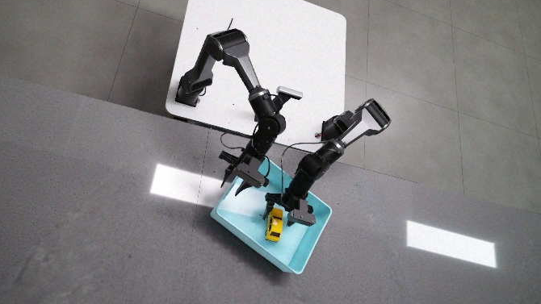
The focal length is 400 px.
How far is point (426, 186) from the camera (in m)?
1.562
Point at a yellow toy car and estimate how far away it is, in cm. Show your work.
Pixel: (274, 219)
Endpoints: (271, 241), (277, 208)
Apparent size = √((277 − 271)² + (241 − 208)²) = 34 px
True size ≈ 10.7 cm
Depth = focal length × true size / apparent size = 400 × 10.7 / 34 = 125.9 cm
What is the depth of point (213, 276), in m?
1.185
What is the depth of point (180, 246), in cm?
118.2
